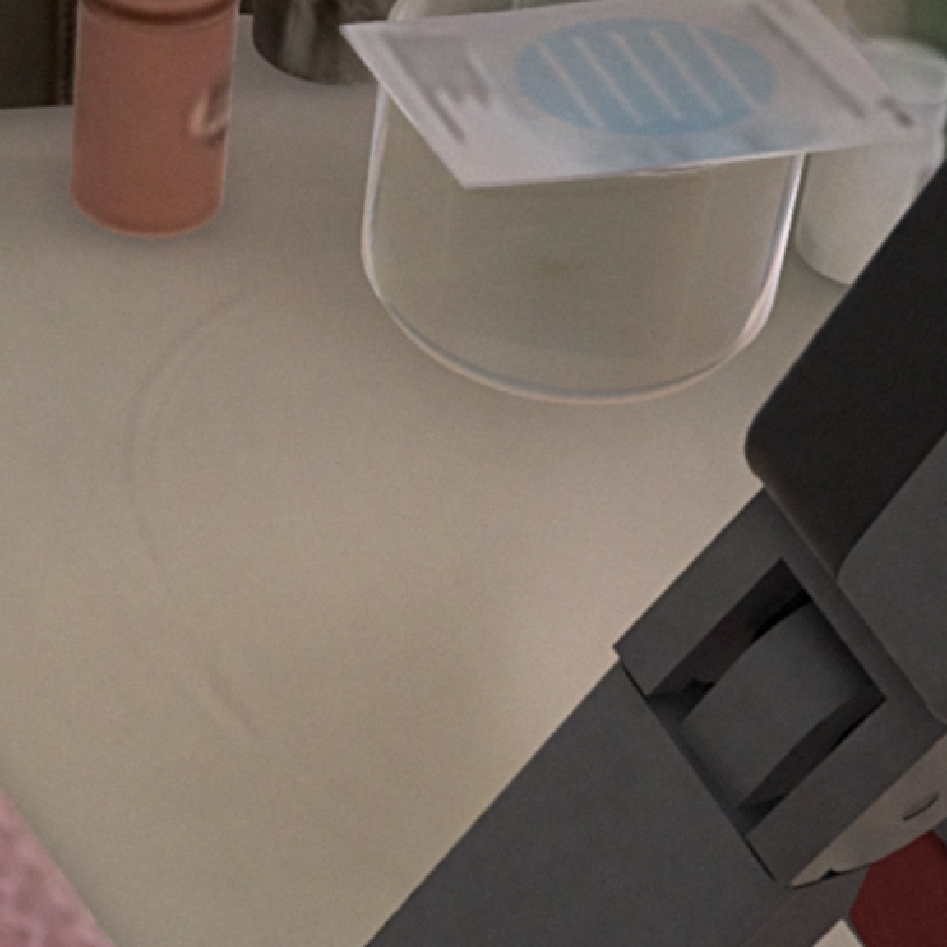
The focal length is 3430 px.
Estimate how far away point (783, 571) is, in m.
0.411
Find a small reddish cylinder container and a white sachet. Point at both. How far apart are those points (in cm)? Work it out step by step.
Small reddish cylinder container: at (166, 76), depth ≈ 90.4 cm
White sachet: at (650, 91), depth ≈ 87.0 cm
Offset in the image plane ≈ 12.4 cm
Depth offset = 90.4 - 87.0 = 3.4 cm
Total distance = √(offset in the image plane² + depth offset²) = √(12.4² + 3.4²) = 12.9 cm
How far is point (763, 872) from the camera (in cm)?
41.2
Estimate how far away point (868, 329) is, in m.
0.374
